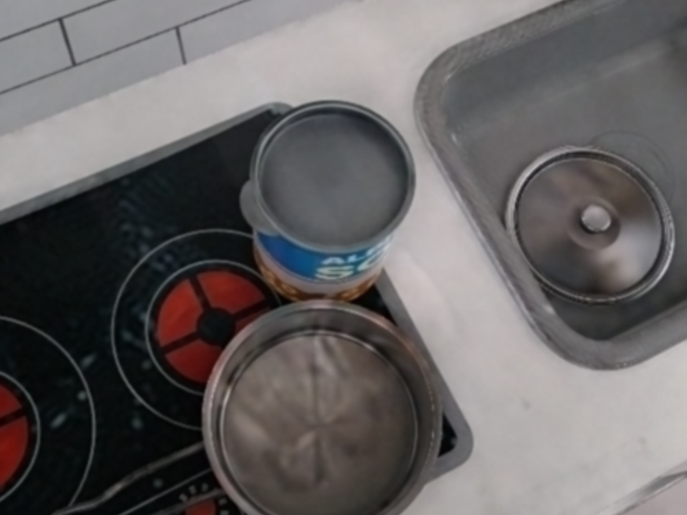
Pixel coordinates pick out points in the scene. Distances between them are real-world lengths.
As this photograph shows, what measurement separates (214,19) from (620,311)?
10.40 inches

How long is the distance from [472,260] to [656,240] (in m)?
0.14

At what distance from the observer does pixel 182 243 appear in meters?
0.44

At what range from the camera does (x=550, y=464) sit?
0.42m

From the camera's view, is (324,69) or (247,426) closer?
(247,426)

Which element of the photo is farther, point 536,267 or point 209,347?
point 536,267

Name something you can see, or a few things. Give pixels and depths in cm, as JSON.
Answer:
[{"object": "silver pot", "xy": [342, 459], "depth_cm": 41.3}, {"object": "lid", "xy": [610, 256], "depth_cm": 52.6}]

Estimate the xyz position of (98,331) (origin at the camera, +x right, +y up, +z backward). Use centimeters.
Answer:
(-10.8, -3.2, -42.3)

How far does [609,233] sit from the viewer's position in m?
0.53

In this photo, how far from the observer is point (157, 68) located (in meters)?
0.47

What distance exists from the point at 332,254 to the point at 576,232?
21.3 centimetres

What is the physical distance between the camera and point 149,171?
44.9cm

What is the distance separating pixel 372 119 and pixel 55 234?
0.16 m

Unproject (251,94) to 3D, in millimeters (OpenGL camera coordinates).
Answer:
(-46, 81, -472)

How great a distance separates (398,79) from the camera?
48.2cm

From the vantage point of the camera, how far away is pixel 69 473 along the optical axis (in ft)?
1.32

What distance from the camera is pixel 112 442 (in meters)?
0.41

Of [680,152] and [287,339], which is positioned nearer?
[287,339]
